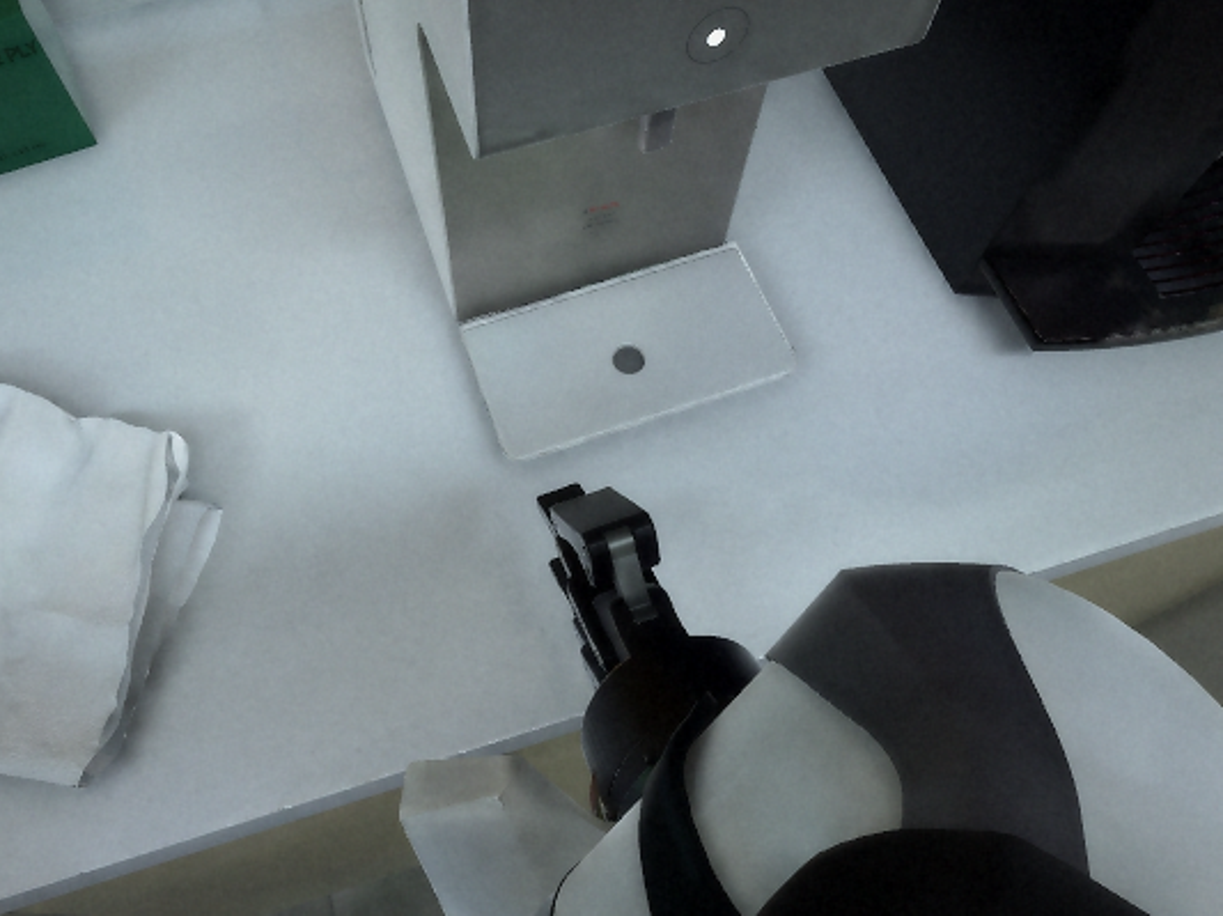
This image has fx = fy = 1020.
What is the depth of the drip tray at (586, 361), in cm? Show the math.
Actual span ≈ 18.2 cm
Opposite edges: (481, 396), (768, 303)
Apparent span = √((768 - 481)² + (396 - 303)²) = 302 px
Depth = focal length · actual span / apparent span = 1020 · 18.2 / 302 = 61.5 cm
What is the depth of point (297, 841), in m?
0.723
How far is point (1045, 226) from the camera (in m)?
0.566
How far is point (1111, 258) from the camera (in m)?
0.591
